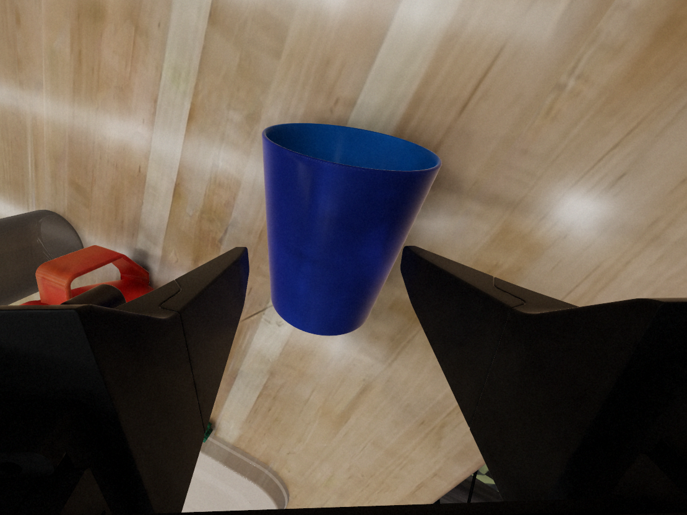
1. What size is the blue cup along its longest edge? Measure in inches.
5 inches
2. What's the range from the camera to the blue cup? Measure in inches.
5 inches
3. Before the grasp: does the blue cup fit within a 5 inches grip aperture? (yes/no)
Yes
